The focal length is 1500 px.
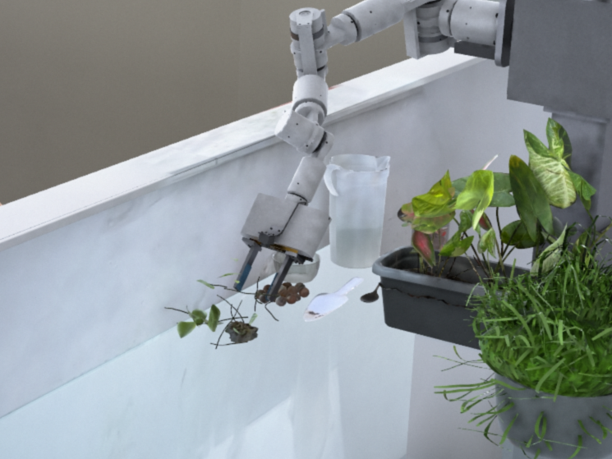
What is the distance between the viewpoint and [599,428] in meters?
2.383

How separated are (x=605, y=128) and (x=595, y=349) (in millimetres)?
805

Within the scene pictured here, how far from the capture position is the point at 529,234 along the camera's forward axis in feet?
8.942

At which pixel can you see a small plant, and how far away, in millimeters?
[238, 328], 2817 millimeters

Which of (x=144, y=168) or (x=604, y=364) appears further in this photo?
(x=144, y=168)

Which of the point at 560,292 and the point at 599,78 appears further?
the point at 599,78

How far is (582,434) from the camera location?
7.811ft

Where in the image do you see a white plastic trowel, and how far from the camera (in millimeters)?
(316, 309), 3002 millimeters

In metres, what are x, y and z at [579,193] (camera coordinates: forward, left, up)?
(2.639, -0.482, 0.064)

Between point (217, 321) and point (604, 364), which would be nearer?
point (604, 364)

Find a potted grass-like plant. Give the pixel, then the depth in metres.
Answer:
(561, 376), 2.339 metres

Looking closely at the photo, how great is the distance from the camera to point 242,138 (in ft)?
9.944

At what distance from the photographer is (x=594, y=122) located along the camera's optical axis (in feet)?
10.063

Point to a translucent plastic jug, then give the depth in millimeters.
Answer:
[347, 185], 3169 millimeters

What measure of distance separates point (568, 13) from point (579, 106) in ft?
0.621

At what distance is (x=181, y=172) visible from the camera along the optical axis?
2.798 metres

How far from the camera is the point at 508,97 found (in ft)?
10.280

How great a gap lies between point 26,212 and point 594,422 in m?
1.000

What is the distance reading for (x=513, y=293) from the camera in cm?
252.3

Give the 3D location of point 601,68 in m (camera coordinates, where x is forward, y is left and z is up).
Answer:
(3.001, -0.592, 0.322)

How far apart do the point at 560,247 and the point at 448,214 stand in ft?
0.855
